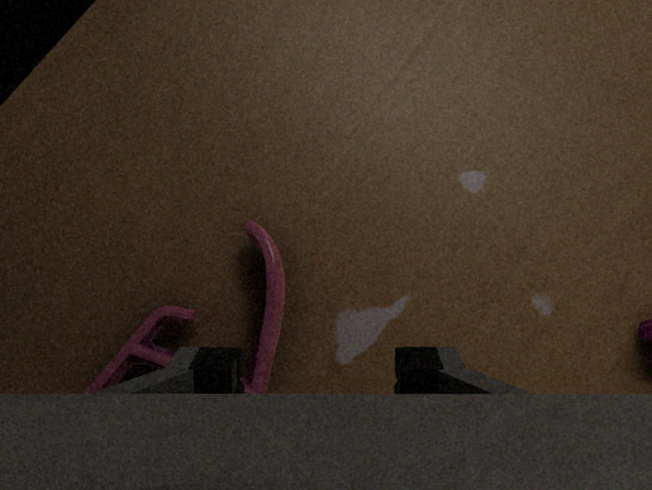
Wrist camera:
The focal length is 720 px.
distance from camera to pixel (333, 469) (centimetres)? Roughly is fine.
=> 10
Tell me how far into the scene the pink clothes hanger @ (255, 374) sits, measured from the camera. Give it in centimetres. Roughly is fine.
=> 26
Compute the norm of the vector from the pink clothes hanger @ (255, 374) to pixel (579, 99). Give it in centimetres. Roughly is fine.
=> 19
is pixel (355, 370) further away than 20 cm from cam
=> Yes
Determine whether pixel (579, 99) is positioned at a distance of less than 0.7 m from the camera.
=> Yes
